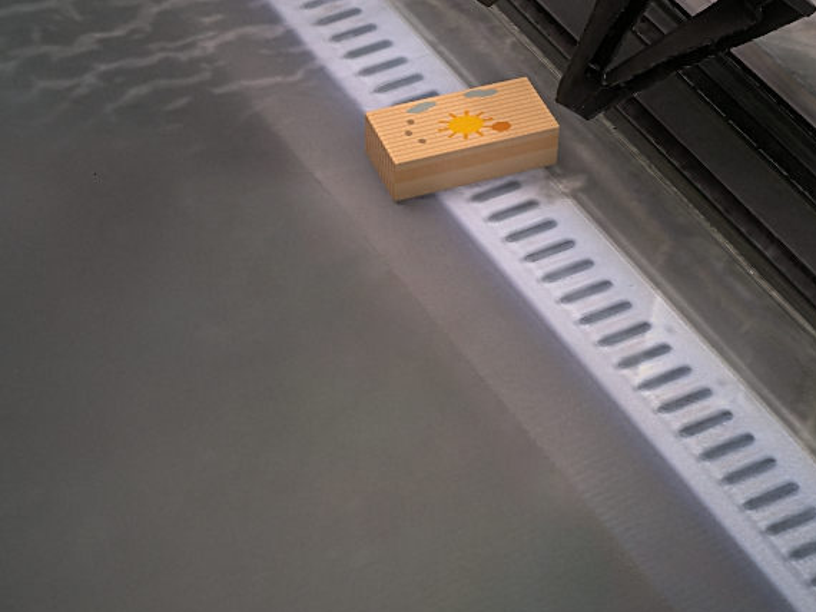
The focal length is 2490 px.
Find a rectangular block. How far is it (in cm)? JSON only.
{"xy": [507, 142], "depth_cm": 81.5}
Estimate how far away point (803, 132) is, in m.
0.853
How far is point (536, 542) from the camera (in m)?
0.703
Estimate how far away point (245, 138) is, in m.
0.836
